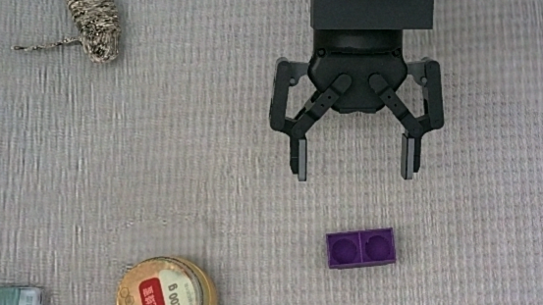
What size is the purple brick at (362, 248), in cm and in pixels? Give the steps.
Real size ≈ 6.4 cm
Endpoints: (327, 252), (394, 245)
Size in pixels = √((394 − 327)² + (252 − 245)²) = 67 px
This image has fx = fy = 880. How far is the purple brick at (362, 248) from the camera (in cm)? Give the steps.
Distance from the camera = focal length × real size ÷ size in pixels = 880 × 6.4 ÷ 67 = 84.1 cm
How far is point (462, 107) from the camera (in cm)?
88.4
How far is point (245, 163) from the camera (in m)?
0.889
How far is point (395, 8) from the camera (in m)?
0.657
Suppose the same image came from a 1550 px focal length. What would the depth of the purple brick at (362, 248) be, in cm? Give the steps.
Distance from the camera = focal length × real size ÷ size in pixels = 1550 × 6.4 ÷ 67 = 148.1 cm
